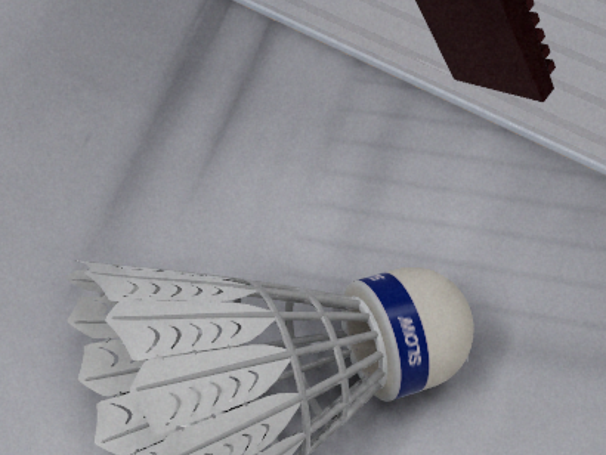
more distant of the spot at pixel (x=346, y=160) / the spot at pixel (x=408, y=340): The spot at pixel (x=346, y=160)
the spot at pixel (x=67, y=359) depth value: 28 centimetres
farther object (the white shuttlecock at pixel (x=427, y=337) | the spot at pixel (x=325, y=149)): The spot at pixel (x=325, y=149)
distance between the white shuttlecock at pixel (x=427, y=337) and the spot at pixel (x=314, y=61): 10 centimetres
the spot at pixel (x=314, y=61) or the spot at pixel (x=470, y=398) in front: The spot at pixel (x=470, y=398)
the spot at pixel (x=599, y=182) camera depth: 28 centimetres
3D distance between the spot at pixel (x=67, y=359) and the spot at pixel (x=599, y=182): 13 centimetres
